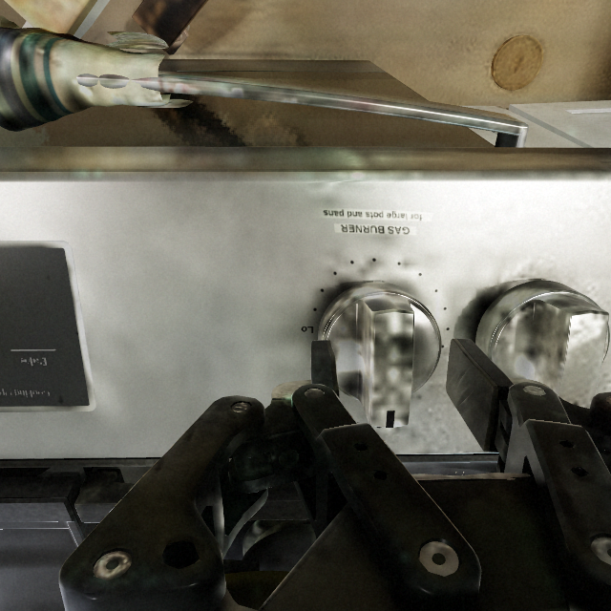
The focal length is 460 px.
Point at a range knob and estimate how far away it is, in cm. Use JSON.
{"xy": [371, 328], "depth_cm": 16.7}
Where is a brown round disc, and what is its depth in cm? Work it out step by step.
Pixel: (510, 62)
Endpoints: (500, 45), (534, 79)
Size in pixels = √((534 − 500)² + (79 − 45)²) = 48 px
True size ≈ 10.3 cm
Depth = focal length × true size / size in pixels = 460 × 10.3 / 48 = 98.7 cm
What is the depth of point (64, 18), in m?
0.303
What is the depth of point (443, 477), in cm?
9.3
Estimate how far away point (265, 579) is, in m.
0.242
